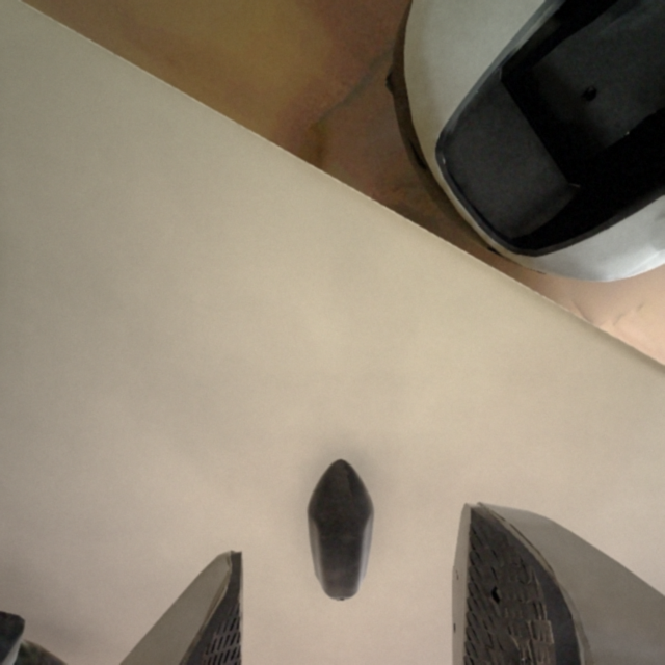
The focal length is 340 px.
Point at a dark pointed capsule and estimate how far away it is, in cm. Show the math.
Pixel: (335, 552)
Edge pixels: (307, 527), (372, 532)
Size in the image = √((372 - 307)² + (532 - 527)²) = 65 px
Actual size ≈ 1.9 cm
Depth = focal length · actual size / size in the image = 340 · 1.9 / 65 = 9.9 cm
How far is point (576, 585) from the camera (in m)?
0.045
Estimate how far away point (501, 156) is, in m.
0.577
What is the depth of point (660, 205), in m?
0.489
